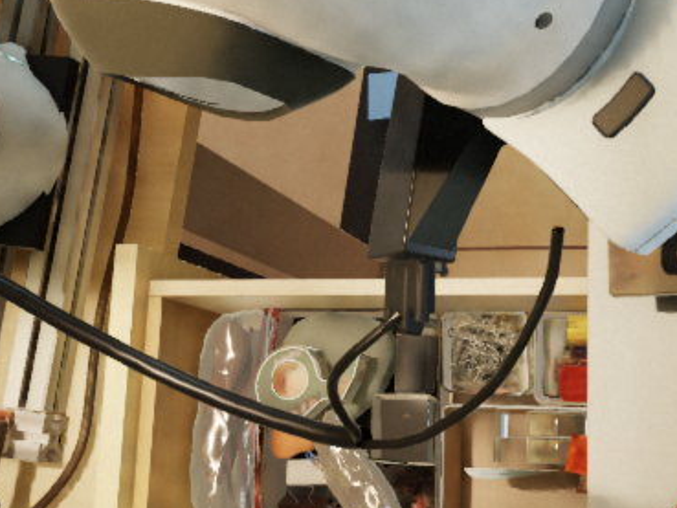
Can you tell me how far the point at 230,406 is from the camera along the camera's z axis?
568 millimetres

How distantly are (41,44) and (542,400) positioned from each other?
22.00 inches

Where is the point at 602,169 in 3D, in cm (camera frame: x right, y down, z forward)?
(7.9, -2.5, 35.8)

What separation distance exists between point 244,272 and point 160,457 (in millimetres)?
823

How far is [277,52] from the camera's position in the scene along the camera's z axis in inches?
14.09

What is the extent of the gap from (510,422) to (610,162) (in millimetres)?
669

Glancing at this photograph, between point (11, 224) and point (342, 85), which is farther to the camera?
point (11, 224)

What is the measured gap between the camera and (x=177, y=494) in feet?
3.28

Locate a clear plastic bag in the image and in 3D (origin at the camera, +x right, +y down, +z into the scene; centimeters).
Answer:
[211,485], at (-10.1, 18.5, 99.0)

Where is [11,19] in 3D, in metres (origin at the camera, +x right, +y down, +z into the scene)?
(-0.296, -0.214, 1.127)

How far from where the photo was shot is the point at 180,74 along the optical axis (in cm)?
36.7

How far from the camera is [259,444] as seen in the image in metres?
1.05

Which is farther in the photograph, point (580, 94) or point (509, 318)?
point (509, 318)

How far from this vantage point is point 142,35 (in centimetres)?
36.7

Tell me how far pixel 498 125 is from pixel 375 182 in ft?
4.47

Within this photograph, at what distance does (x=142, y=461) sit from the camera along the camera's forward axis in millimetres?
961

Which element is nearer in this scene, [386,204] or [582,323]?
[386,204]

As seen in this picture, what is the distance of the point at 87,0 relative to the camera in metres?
0.38
